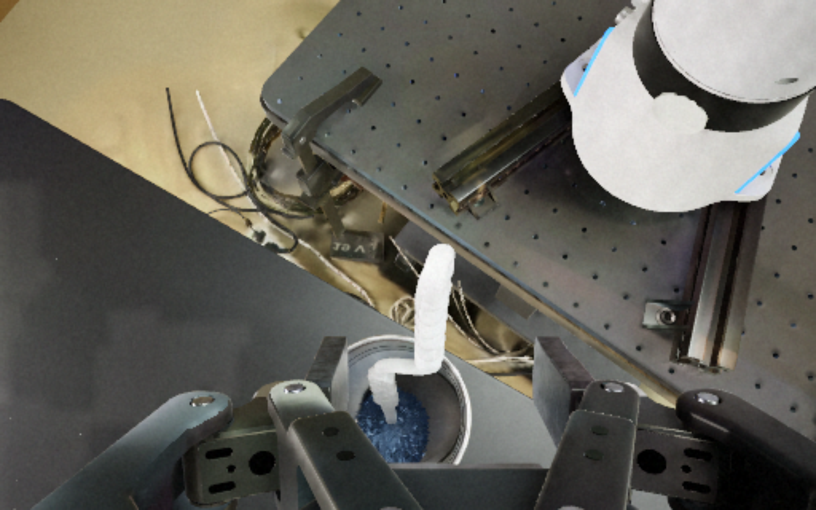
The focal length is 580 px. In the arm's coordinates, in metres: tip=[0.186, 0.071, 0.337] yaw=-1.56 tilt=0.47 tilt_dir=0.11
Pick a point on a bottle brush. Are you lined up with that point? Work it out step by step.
Bottle brush: pixel (389, 424)
Going straight down, the gripper lands at: (439, 401)
Offset right in the image ≈ -0.038 m
Offset up in the image ≈ -0.020 m
Image right, in the arm's axes = (cos(yaw), sin(yaw)) = (cos(-1.56), sin(-1.56)) = (0.011, -1.000)
Image up, in the arm's axes = (-sin(yaw), cos(yaw)) = (1.000, 0.011)
Move = offset right × image right + offset up × image up = -0.038 × (0.011, -1.000) + (-0.020) × (1.000, 0.011) = (-0.020, 0.038) m
Target = tip + move = (0.186, 0.071) + (-0.020, 0.038) = (0.166, 0.109) m
Length of the move = √((-0.020)² + 0.038²) = 0.043 m
Lined up (within 0.02 m)? 0.043 ≥ 0.02, so no
